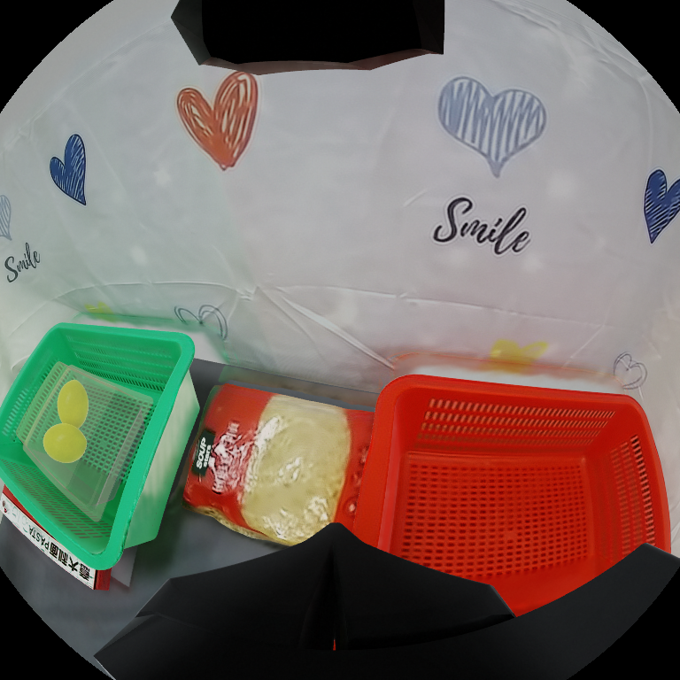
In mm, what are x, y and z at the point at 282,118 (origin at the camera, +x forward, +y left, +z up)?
(152, 40, 156)

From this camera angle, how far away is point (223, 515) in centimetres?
22.6

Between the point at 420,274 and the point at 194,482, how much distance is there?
11.83 inches

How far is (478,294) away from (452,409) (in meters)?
0.108

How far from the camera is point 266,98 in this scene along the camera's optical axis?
0.141 meters

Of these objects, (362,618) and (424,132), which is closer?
(362,618)

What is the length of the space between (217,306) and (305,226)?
15.0 centimetres

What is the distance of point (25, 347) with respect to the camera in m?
0.264

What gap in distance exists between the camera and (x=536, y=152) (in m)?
0.132

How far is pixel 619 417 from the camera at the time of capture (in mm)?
206

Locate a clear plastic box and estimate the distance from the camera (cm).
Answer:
[85, 427], 20.5 cm

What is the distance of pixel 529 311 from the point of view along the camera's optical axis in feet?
0.766

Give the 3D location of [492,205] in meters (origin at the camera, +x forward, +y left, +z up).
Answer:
(0.174, -0.115, 0.101)

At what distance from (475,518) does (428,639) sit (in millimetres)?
293

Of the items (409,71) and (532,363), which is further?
(532,363)

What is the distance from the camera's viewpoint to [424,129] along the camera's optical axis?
146mm

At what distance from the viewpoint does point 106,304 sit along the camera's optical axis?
329 millimetres

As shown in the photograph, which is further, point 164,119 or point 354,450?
point 354,450
